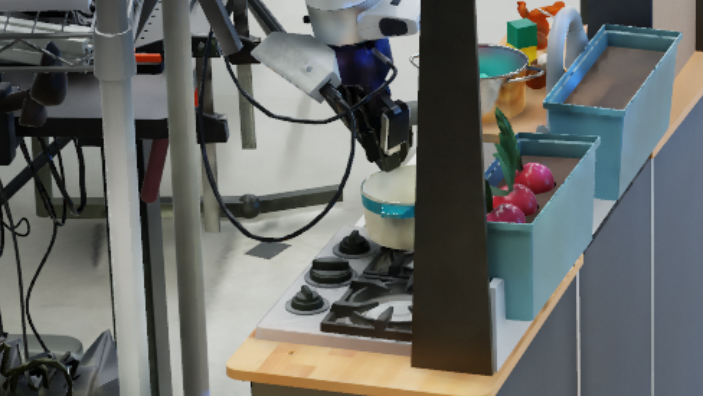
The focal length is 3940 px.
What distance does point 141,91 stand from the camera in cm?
463.5

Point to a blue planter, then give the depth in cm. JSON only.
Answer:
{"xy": [625, 77], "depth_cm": 459.6}

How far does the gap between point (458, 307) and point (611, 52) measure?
0.611 m

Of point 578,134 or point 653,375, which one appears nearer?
point 578,134

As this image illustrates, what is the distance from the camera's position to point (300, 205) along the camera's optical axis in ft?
20.027

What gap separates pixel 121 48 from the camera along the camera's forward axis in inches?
120.30

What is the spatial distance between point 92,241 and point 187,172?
8.095 feet

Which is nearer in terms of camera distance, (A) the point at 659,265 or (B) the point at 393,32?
(B) the point at 393,32

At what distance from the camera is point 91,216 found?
6.095m

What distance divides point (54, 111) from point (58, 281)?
133.3 centimetres

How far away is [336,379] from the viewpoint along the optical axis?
4197 mm

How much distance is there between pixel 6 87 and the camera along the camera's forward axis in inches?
178.47

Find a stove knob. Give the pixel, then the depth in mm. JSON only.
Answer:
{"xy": [327, 271], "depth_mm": 4394}

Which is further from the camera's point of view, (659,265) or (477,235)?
(659,265)

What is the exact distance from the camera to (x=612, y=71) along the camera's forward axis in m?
4.613

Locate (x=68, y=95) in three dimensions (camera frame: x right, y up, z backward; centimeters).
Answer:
(-33.3, 12.0, -463.0)

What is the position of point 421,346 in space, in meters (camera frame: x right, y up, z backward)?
(0.075, -0.158, -4.200)

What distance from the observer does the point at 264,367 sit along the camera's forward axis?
4.230m

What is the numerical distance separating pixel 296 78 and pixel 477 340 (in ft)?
1.259
